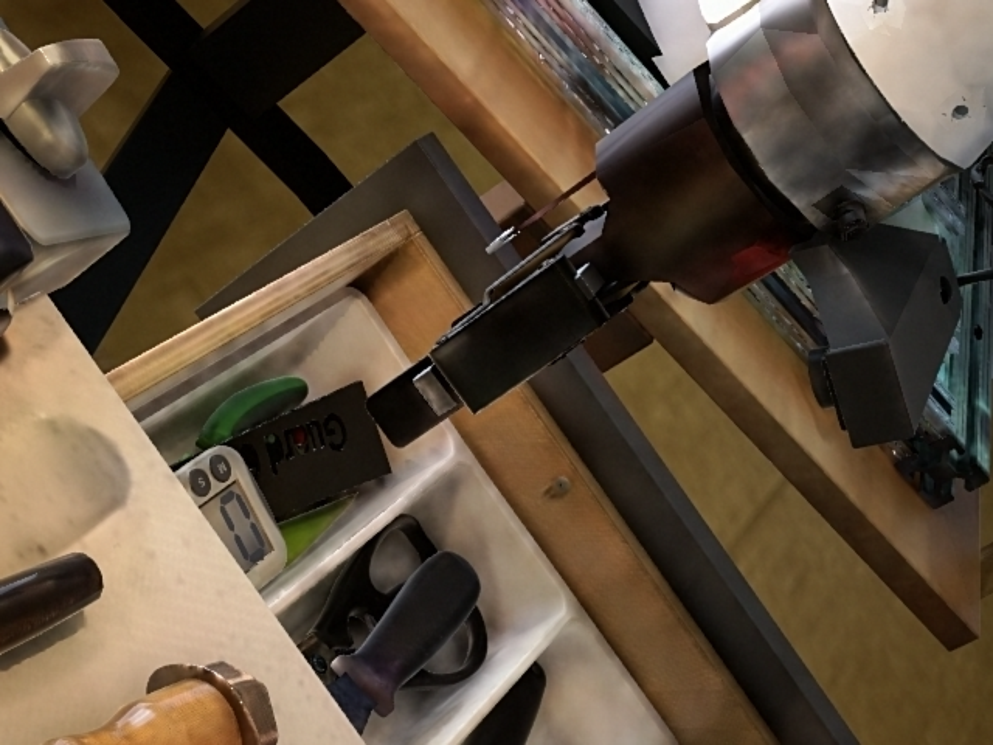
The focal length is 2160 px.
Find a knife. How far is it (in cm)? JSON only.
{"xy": [405, 621], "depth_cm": 94.3}
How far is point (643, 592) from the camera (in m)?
1.03
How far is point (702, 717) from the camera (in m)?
1.03
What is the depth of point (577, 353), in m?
1.03
